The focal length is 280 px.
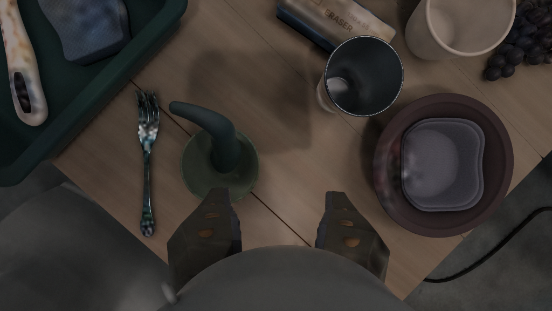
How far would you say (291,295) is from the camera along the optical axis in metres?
0.062

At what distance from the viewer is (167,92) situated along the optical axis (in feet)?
1.129

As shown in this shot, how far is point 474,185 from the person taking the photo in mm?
331

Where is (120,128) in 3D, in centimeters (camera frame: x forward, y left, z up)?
(34.6, 19.3, 3.3)

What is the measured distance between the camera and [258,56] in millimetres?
345

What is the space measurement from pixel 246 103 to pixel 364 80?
0.467 ft

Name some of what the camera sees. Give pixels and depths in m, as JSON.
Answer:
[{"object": "curved tapered toy", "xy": [221, 137], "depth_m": 0.231}, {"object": "brush", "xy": [18, 69], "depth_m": 0.313}, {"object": "silver fork", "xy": [148, 227], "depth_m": 0.353}, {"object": "metal cup", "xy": [356, 82], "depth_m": 0.333}]

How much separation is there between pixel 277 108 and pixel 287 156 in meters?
0.062

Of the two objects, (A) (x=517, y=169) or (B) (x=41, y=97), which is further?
(A) (x=517, y=169)

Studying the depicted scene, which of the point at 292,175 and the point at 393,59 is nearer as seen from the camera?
the point at 393,59

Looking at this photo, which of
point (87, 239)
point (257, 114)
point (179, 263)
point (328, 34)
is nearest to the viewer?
point (179, 263)

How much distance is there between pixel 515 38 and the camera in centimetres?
34.0

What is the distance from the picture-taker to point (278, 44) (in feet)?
1.130

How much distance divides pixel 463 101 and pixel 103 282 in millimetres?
640

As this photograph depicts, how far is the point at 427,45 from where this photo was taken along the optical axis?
0.304 m

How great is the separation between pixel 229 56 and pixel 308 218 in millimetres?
228

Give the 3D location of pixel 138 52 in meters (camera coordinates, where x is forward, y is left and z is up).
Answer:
(0.272, 0.135, 0.101)

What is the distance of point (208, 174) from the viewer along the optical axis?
334 mm
